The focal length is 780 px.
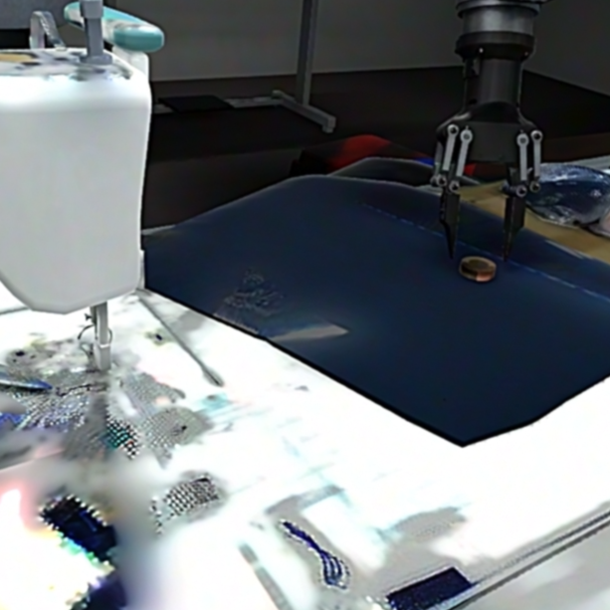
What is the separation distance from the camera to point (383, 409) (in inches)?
21.30

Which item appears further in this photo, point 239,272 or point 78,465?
point 239,272

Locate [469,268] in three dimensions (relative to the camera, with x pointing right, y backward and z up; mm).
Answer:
(150, -710, 34)

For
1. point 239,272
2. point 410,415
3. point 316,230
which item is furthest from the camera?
point 316,230

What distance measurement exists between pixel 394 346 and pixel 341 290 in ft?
0.31

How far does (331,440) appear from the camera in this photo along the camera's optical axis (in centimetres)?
50.6

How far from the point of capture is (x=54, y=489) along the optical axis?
1.458 ft

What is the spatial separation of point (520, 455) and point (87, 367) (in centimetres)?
30.2

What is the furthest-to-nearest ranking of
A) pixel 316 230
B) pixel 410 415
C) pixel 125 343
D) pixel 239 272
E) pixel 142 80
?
pixel 316 230, pixel 239 272, pixel 125 343, pixel 410 415, pixel 142 80

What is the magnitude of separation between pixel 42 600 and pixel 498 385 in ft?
1.10

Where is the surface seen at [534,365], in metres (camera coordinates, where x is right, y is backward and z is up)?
(0.174, -0.592, -0.046)

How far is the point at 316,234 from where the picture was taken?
30.41 inches

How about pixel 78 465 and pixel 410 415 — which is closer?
pixel 78 465

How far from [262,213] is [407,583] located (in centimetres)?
47.6

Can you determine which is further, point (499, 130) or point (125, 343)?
point (499, 130)

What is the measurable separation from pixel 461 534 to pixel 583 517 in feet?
0.26

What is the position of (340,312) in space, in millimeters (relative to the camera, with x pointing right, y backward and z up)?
(29, -636, -6)

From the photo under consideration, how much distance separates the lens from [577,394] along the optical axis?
57.8cm

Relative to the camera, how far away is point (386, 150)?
6.979 ft

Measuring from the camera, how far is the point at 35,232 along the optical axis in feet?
1.44

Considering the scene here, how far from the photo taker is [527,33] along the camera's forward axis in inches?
26.81

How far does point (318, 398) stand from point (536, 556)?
179 mm

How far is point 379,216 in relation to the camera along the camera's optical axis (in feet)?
2.72
